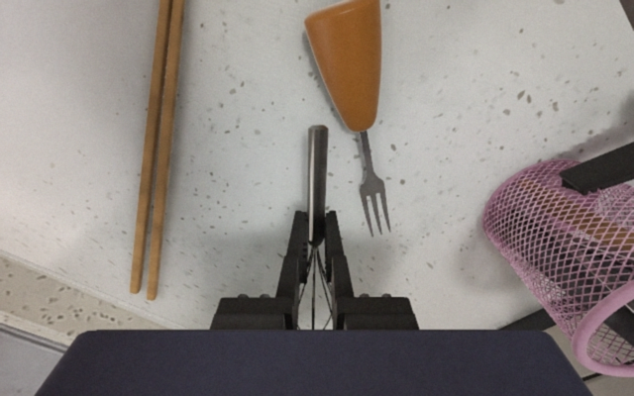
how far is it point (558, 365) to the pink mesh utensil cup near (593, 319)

roughly 6.7 cm

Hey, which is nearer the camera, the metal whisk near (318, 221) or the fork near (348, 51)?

the fork

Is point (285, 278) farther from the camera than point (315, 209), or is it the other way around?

point (315, 209)

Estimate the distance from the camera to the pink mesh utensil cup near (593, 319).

roughly 11.5 cm

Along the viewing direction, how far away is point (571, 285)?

roughly 15.8 cm

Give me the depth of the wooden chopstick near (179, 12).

roughly 13.0 cm

